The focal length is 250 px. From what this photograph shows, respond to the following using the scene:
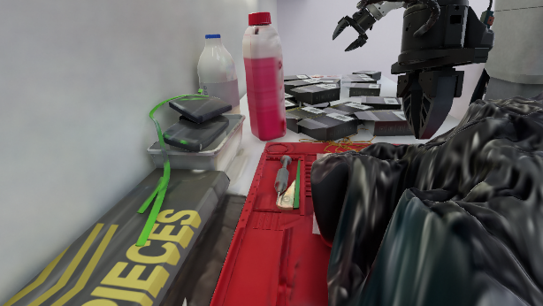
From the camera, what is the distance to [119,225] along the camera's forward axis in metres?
0.25

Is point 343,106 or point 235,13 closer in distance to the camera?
point 343,106

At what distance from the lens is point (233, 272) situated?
0.23 metres

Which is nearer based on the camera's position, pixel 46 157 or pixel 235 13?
pixel 46 157

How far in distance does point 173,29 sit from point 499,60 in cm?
68.1

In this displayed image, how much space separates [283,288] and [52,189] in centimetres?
22.0

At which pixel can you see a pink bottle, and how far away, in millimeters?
(272, 113), 483 millimeters

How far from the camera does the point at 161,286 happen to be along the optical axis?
0.20 meters

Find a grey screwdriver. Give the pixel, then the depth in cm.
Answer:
(279, 180), 33.6 cm

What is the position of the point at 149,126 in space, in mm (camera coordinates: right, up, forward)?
(-177, 40, 352)

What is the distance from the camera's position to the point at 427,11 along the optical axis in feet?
0.94

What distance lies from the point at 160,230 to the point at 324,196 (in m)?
0.16

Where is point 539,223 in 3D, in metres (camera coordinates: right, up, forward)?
(0.130, -0.034, 0.125)

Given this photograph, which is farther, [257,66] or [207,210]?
[257,66]

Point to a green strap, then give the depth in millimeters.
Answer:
[149,225], 249 millimeters

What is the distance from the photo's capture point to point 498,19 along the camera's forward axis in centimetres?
53.5

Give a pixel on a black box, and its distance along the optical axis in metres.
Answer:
(378,118), 0.499 metres

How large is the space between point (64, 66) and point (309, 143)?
14.74 inches

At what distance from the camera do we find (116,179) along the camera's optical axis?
0.29 metres

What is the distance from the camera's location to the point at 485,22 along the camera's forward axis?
1.032ft

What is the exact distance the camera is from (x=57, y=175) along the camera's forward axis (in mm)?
220
